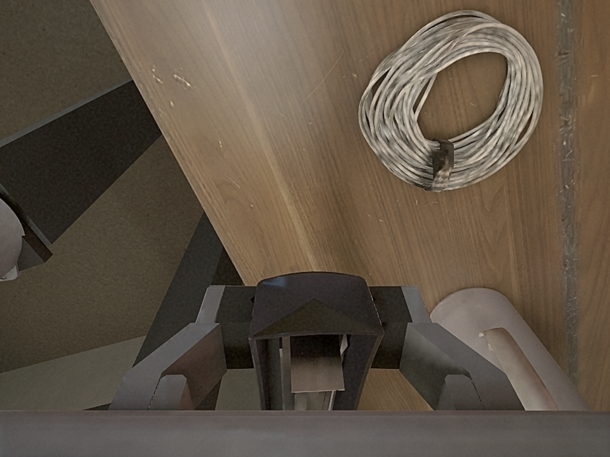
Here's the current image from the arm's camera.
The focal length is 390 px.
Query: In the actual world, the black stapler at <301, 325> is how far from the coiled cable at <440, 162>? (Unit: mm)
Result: about 390 mm
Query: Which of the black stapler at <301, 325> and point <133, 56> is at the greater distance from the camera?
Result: point <133, 56>
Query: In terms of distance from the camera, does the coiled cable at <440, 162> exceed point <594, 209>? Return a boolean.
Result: false
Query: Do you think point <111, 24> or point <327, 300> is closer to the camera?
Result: point <327, 300>
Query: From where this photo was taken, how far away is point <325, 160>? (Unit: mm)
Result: about 493 mm
